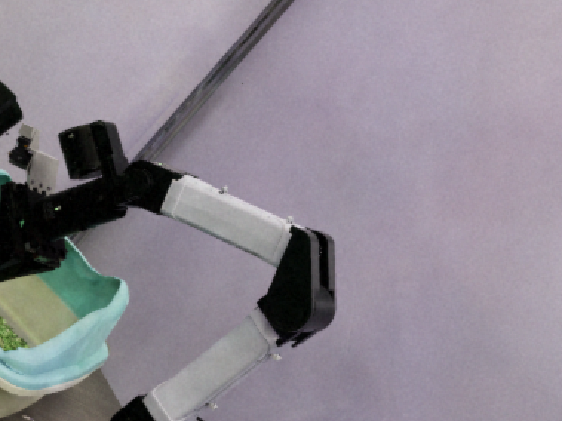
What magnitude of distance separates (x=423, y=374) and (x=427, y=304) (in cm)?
10.2

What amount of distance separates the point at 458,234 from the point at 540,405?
0.321 metres

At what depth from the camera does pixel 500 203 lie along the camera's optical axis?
12.718 ft

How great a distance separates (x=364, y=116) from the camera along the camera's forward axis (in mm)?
4128

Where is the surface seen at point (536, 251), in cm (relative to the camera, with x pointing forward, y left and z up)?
(379.7, -33.1, -5.3)

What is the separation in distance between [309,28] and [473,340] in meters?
0.683

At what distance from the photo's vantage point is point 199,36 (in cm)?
434.2

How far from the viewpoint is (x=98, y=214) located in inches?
144.75

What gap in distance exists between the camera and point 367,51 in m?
4.182

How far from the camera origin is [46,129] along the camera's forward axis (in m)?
4.327

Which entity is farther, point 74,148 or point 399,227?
point 399,227

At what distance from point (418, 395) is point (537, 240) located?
0.255 meters

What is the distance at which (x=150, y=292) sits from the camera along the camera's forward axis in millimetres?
4279

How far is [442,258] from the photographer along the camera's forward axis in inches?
153.76

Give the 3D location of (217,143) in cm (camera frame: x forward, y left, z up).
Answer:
(432.0, 9.4, 10.0)

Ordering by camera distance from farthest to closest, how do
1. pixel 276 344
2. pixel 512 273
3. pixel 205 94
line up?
pixel 205 94
pixel 512 273
pixel 276 344

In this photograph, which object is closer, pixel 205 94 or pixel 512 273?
pixel 512 273

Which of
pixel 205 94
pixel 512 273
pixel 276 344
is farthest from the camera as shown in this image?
pixel 205 94

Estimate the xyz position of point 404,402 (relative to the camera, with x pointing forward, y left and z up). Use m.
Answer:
(3.841, -0.162, -0.252)

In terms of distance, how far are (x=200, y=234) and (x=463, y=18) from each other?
1.678 feet

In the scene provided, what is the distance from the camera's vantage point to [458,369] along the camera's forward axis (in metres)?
3.800

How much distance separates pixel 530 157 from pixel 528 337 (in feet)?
0.878

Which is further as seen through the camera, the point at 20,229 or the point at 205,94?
the point at 205,94
